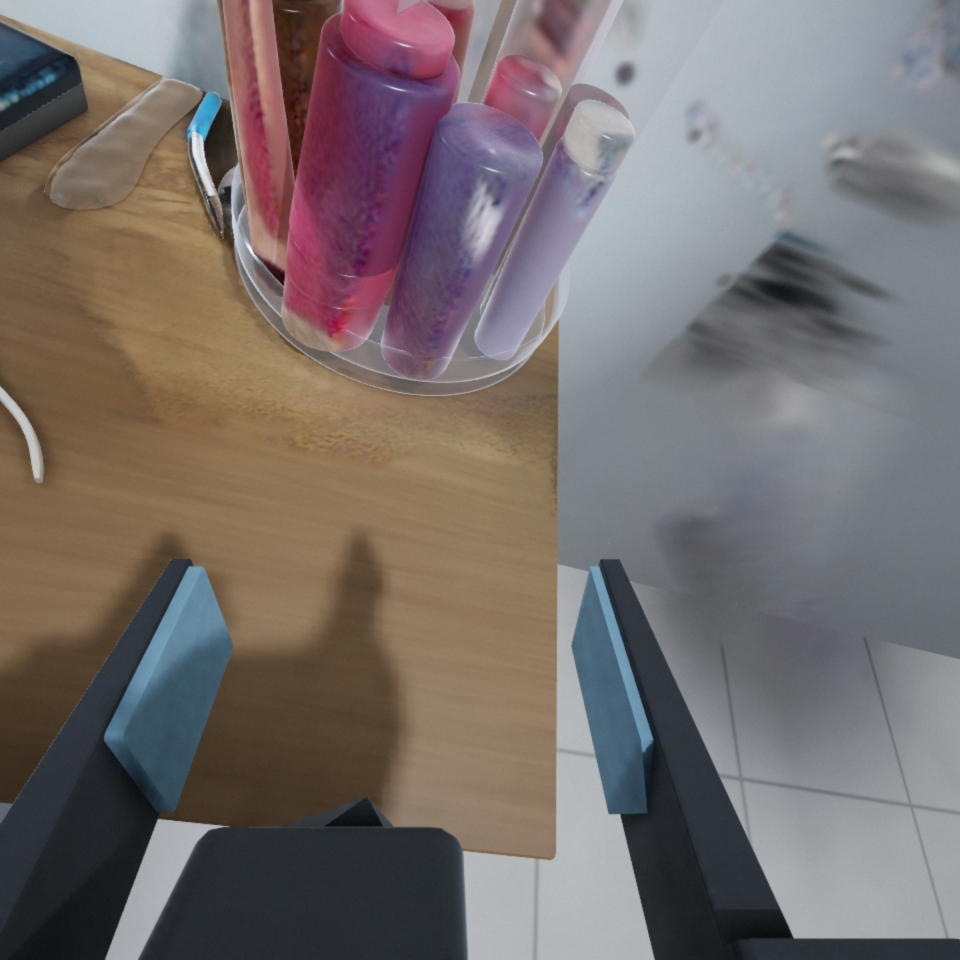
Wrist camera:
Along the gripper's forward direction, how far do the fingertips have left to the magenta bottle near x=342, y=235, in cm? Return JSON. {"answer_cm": 17.6}
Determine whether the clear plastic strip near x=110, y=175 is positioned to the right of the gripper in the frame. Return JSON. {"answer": false}
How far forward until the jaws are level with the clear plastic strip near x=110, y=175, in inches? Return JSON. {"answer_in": 12.1}
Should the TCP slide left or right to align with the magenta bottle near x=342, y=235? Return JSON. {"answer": "left"}
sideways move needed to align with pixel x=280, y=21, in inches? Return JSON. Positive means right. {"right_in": -2.3}
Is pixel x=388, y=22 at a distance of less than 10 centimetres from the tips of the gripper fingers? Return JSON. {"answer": false}
